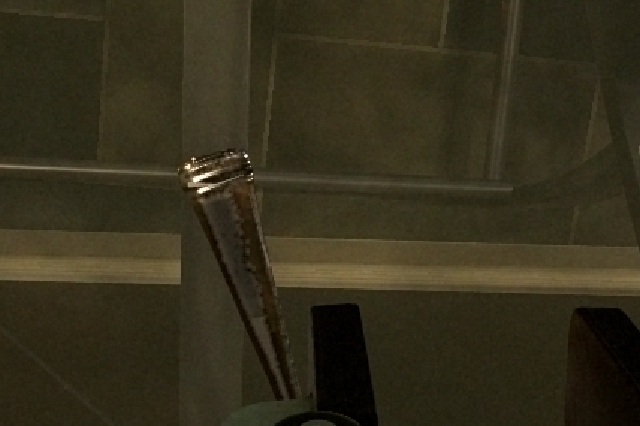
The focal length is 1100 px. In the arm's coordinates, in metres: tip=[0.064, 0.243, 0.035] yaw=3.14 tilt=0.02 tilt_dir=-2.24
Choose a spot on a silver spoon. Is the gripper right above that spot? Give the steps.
Silver spoon: pixel (222, 175)
Spot straight below the gripper: (388, 173)
Gap right in the image ≈ -0.041 m
Gap up in the image ≈ 0.001 m
Image right, in the arm's axes = (cos(yaw), sin(yaw)) = (cos(3.14), sin(3.14)) = (-1.000, 0.002)
Image up, in the arm's axes = (-sin(yaw), cos(yaw)) = (-0.002, -1.000)
Move = gap right · image right + gap up · image up = -0.041 · (-1.000, 0.002) + 0.001 · (-0.002, -1.000) = (0.041, -0.001) m
New position = tip + move = (0.064, 0.243) + (0.041, -0.001) = (0.105, 0.242) m
Length of the move = √(0.041² + (-0.001)²) = 0.041 m
Lined up (within 0.02 m)? 0.041 ≥ 0.02, so no
